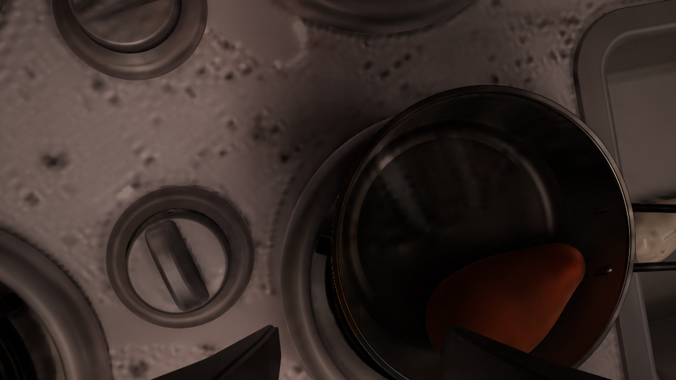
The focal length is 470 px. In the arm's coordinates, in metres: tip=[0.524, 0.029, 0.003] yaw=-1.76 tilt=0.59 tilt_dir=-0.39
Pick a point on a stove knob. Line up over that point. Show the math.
Stove knob: at (193, 258)
Spot straight below the gripper: (347, 312)
Offset right in the image ≈ -0.050 m
Offset up in the image ≈ 0.010 m
Image right, in the arm's axes = (cos(yaw), sin(yaw)) = (cos(-1.76), sin(-1.76)) = (-0.188, -0.982)
Image up, in the arm's axes = (-sin(yaw), cos(yaw)) = (0.982, -0.188)
Move = offset right · image right + offset up · image up = -0.050 · (-0.188, -0.982) + 0.010 · (0.982, -0.188) = (0.019, 0.047) m
Target = tip + move = (0.524, 0.029) + (0.019, 0.047) = (0.543, 0.076) m
Length of the move = √(0.019² + 0.047²) = 0.051 m
Lined up to begin with (within 0.02 m)? 0.051 ≥ 0.02, so no
